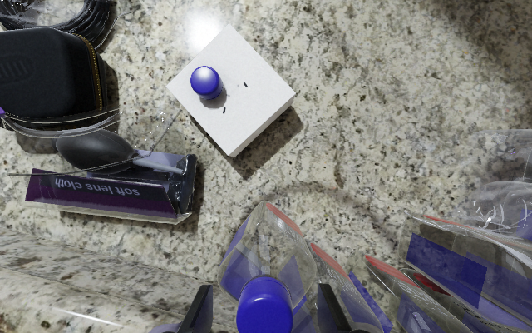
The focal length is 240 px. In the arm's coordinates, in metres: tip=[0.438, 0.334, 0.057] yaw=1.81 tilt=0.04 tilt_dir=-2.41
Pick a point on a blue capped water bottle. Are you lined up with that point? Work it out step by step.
Blue capped water bottle: at (267, 239)
Spot straight below the gripper: (265, 287)
Offset right in the picture ≈ 0.001 m
Offset up in the picture ≈ 0.021 m
Picture right, in the arm's axes = (cos(yaw), sin(yaw)) = (cos(1.81), sin(1.81)) = (-0.237, 0.972)
Picture up, in the arm's axes = (-sin(yaw), cos(yaw)) = (-0.972, -0.237)
Move = offset right × picture right + offset up × picture up = 0.001 × (-0.237, 0.972) + 0.021 × (-0.972, -0.237) = (-0.021, -0.004) m
Target = tip + move = (0.438, 0.334) + (-0.021, -0.004) = (0.417, 0.330) m
Length of the move = √((-0.021)² + (-0.004)²) = 0.021 m
Lined up (within 0.02 m)? 0.021 ≥ 0.02, so no
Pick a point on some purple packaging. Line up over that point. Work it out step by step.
Purple packaging: at (80, 176)
Spot straight below the gripper: (265, 287)
Offset right in the picture ≈ -0.182 m
Offset up in the picture ≈ 0.060 m
Picture right, in the arm's axes = (cos(yaw), sin(yaw)) = (cos(1.81), sin(1.81)) = (-0.237, 0.972)
Picture up, in the arm's axes = (-sin(yaw), cos(yaw)) = (-0.972, -0.237)
Move = offset right × picture right + offset up × picture up = -0.182 × (-0.237, 0.972) + 0.060 × (-0.972, -0.237) = (-0.015, -0.191) m
Target = tip + move = (0.438, 0.334) + (-0.015, -0.191) = (0.423, 0.143) m
Length of the move = √((-0.015)² + (-0.191)²) = 0.192 m
Lined up to begin with (within 0.02 m)? 0.192 ≥ 0.02, so no
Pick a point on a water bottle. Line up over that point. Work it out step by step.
Water bottle: at (480, 275)
Spot straight below the gripper: (265, 287)
Offset right in the picture ≈ 0.164 m
Offset up in the picture ≈ -0.011 m, ignoring height (the point only appears above the landing spot because of the viewpoint)
Picture right, in the arm's axes = (cos(yaw), sin(yaw)) = (cos(1.81), sin(1.81)) = (-0.237, 0.972)
Picture up, in the arm's axes = (-sin(yaw), cos(yaw)) = (-0.972, -0.237)
Move = offset right × picture right + offset up × picture up = 0.164 × (-0.237, 0.972) + (-0.011) × (-0.972, -0.237) = (-0.028, 0.162) m
Target = tip + move = (0.438, 0.334) + (-0.028, 0.162) = (0.410, 0.496) m
Length of the move = √((-0.028)² + 0.162²) = 0.164 m
Lined up to begin with (within 0.02 m)? 0.164 ≥ 0.02, so no
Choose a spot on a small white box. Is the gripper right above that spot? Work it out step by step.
Small white box: at (244, 96)
Spot straight below the gripper: (265, 287)
Offset right in the picture ≈ -0.025 m
Offset up in the picture ≈ 0.146 m
Picture right, in the arm's axes = (cos(yaw), sin(yaw)) = (cos(1.81), sin(1.81)) = (-0.237, 0.972)
Picture up, in the arm's axes = (-sin(yaw), cos(yaw)) = (-0.972, -0.237)
Move = offset right × picture right + offset up × picture up = -0.025 × (-0.237, 0.972) + 0.146 × (-0.972, -0.237) = (-0.136, -0.059) m
Target = tip + move = (0.438, 0.334) + (-0.136, -0.059) = (0.302, 0.275) m
Length of the move = √((-0.136)² + (-0.059)²) = 0.148 m
Lined up (within 0.02 m)? 0.148 ≥ 0.02, so no
